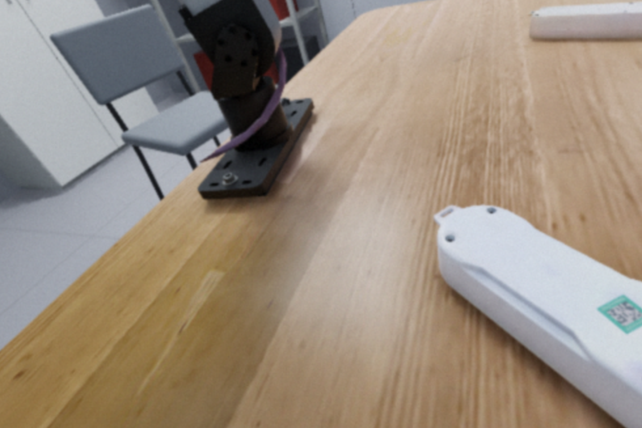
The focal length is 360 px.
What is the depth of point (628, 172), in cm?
27.2
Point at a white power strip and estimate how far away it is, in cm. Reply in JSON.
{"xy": [620, 326], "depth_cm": 15.0}
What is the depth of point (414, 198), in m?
0.297
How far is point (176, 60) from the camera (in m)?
1.544
